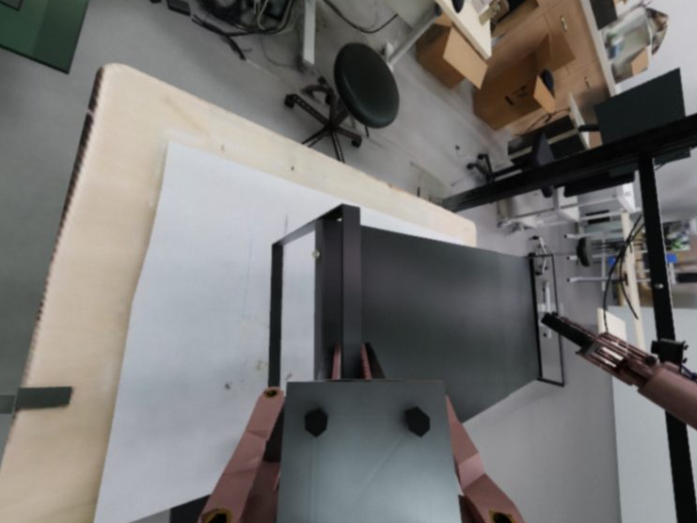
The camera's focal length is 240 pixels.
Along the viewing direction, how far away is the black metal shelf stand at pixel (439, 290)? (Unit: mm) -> 268 mm
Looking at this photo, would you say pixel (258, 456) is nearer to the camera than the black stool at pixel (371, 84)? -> yes
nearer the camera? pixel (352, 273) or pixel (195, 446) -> pixel (352, 273)
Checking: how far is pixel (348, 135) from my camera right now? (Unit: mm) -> 1289 mm
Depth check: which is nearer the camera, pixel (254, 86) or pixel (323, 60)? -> pixel (254, 86)
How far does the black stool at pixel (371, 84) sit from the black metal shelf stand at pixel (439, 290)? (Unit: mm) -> 992 mm
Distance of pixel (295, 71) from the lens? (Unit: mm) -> 1237 mm
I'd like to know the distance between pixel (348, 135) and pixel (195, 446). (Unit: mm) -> 1359 mm
